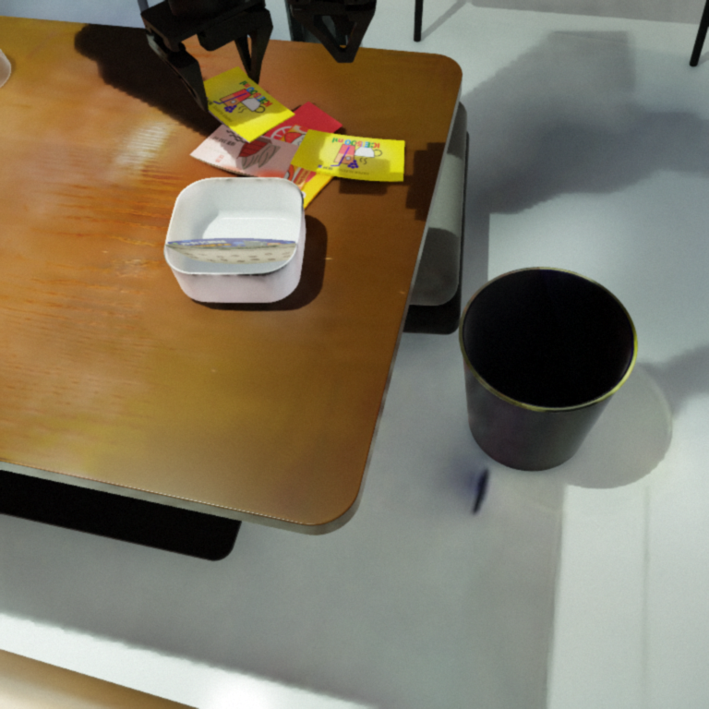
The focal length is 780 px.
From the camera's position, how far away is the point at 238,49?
0.80m

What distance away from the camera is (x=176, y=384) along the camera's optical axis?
0.70m

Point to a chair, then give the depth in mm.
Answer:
[693,63], 1771 mm

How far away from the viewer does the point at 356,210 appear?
80.4 cm

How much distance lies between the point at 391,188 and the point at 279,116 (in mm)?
137

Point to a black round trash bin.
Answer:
(524, 369)

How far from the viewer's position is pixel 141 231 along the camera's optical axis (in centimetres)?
81.0

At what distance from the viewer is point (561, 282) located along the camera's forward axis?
118.8cm

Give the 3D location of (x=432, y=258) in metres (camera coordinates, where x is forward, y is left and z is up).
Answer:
(1.274, -0.128, 0.158)

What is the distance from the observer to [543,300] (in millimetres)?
1230

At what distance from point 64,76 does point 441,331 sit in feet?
2.33

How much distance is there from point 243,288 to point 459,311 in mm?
675

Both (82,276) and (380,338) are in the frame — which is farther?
(82,276)

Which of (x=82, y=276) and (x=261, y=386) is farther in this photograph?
(x=82, y=276)

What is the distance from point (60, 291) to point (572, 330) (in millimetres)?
804

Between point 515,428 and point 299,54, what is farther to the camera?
point 515,428

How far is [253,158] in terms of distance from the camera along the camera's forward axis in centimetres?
84.3

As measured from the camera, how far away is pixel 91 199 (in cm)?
84.0

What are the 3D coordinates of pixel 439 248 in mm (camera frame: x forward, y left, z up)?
(1285, -141, 175)

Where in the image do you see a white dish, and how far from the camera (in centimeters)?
(215, 209), 80.0 centimeters

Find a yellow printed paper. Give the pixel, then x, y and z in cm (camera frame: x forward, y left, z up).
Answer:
(256, 115), at (77.3, 9.8, 23.7)
